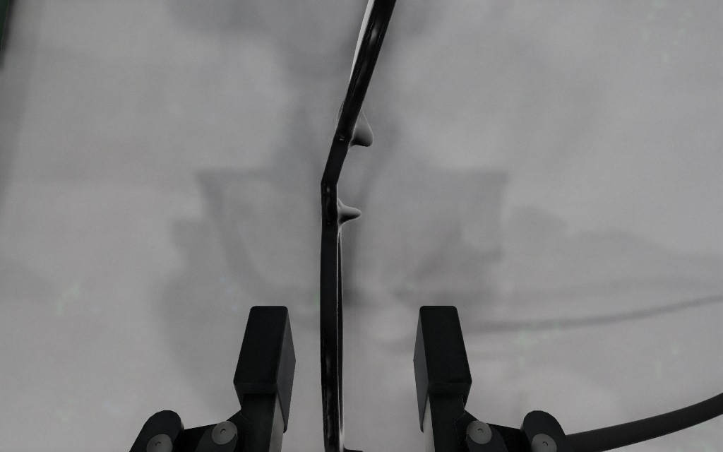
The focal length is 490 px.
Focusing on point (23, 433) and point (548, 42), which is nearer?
point (548, 42)

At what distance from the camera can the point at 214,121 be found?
0.464ft

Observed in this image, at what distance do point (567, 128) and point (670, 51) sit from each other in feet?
0.110

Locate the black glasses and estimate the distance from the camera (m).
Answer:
(330, 357), 0.098 m

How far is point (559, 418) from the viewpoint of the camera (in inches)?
6.64

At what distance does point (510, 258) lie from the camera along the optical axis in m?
0.153

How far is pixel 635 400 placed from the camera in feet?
0.547

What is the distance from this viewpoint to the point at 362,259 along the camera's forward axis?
0.153 m

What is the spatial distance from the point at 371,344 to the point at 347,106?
0.094 meters

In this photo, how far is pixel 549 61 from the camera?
0.449 feet

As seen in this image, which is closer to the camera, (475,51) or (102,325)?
(475,51)

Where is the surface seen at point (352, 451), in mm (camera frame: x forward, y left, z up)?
(121, 2, -56)

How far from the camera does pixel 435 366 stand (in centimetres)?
8.9

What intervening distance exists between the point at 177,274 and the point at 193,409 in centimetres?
5.0

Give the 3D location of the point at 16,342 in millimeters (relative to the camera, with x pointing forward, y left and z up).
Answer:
(161, 113, -38)

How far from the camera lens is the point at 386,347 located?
16.1 centimetres

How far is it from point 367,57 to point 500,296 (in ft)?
0.324
